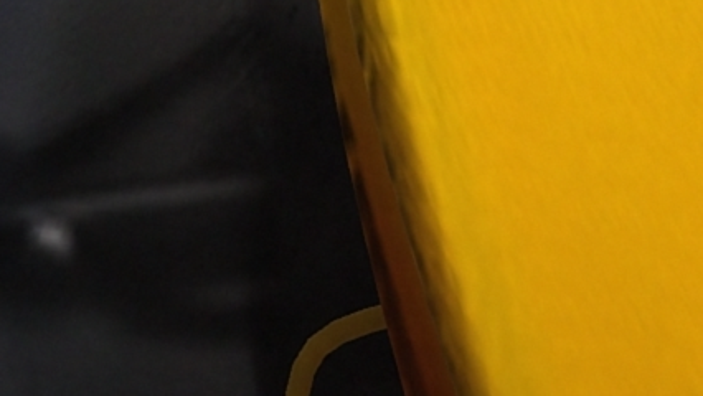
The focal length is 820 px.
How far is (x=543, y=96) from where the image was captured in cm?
6.4

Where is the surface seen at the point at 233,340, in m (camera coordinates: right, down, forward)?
(-0.018, 0.022, 0.122)

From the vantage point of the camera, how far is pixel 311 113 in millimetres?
143

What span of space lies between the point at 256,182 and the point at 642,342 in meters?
0.087

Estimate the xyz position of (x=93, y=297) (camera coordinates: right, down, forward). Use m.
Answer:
(-0.040, 0.015, 0.125)

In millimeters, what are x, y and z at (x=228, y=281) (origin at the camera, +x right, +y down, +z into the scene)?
(-19, 13, 127)

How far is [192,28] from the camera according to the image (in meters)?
0.146

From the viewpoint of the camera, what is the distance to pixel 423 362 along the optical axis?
0.070 meters

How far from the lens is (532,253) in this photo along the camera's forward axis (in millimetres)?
59

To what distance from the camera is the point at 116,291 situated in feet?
0.411

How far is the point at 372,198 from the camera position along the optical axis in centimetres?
7.2

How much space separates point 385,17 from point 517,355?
2.7cm

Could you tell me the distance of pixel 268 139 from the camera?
14.0cm

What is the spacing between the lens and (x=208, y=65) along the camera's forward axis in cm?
14.4
